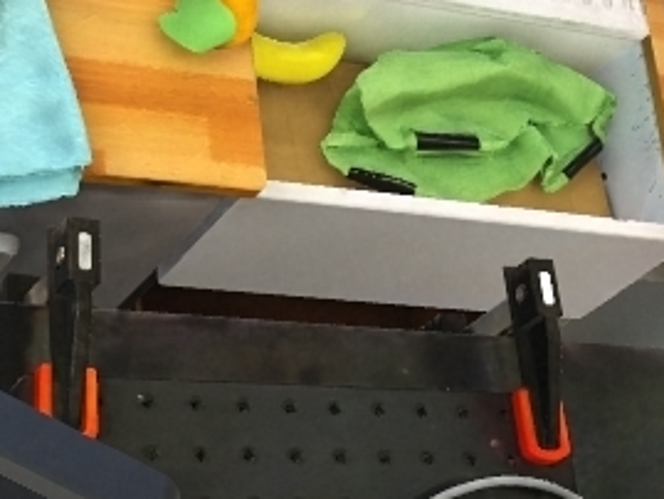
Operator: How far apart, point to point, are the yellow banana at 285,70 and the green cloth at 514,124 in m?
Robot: 0.18 meters
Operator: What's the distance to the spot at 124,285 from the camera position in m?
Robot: 1.37 meters
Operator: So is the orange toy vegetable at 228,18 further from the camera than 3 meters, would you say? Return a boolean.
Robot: false
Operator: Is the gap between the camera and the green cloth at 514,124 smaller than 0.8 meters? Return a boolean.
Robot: false
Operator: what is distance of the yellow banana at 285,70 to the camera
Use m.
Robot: 1.38 meters
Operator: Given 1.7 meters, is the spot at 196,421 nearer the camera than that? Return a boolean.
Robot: true
